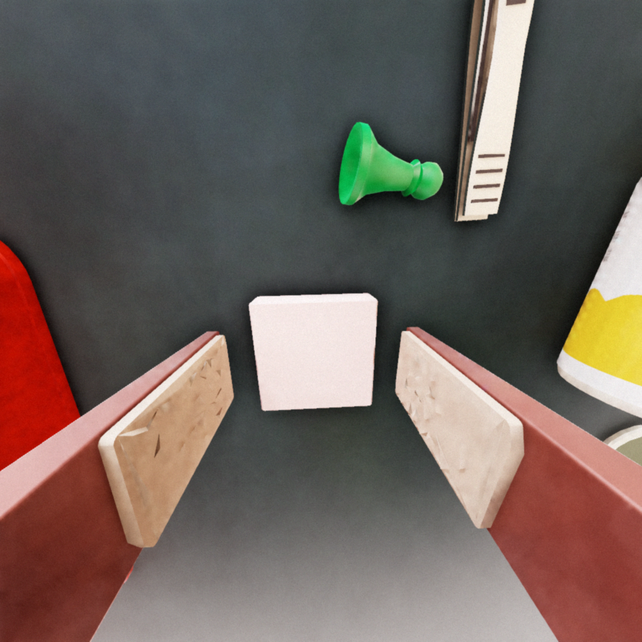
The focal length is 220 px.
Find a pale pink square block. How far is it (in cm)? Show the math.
Position in the image: (298, 368)
Opposite edges: (255, 353), (374, 350)
Apparent size = √((374 − 255)² + (353 − 350)²) = 119 px
Actual size ≈ 3.8 cm
Depth = focal length × actual size ÷ apparent size = 220 × 3.8 ÷ 119 = 7.0 cm
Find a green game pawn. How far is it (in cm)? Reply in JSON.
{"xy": [371, 168], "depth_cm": 5.0}
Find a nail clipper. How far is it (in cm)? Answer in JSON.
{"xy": [493, 144], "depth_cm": 5.7}
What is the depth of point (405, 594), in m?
0.13
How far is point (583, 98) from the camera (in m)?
0.06
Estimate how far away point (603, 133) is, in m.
0.06
